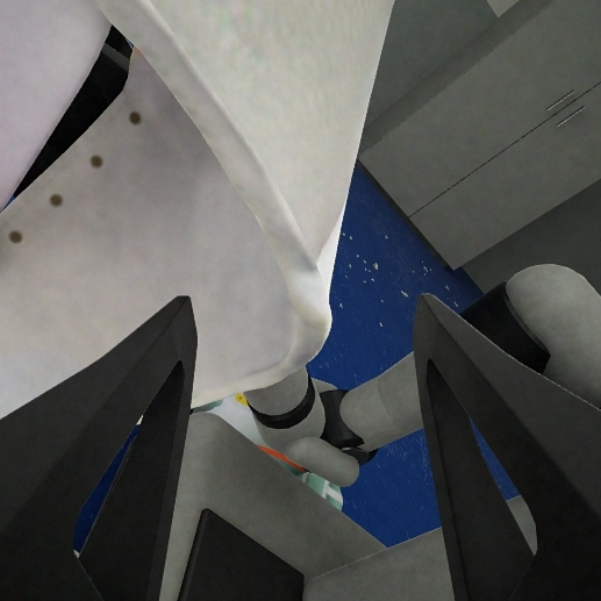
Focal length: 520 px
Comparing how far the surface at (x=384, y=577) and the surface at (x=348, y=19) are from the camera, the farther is the surface at (x=384, y=577).
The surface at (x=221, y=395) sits 19.6 centimeters from the camera.
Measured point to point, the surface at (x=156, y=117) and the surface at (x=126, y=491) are 13.0 centimeters apart.
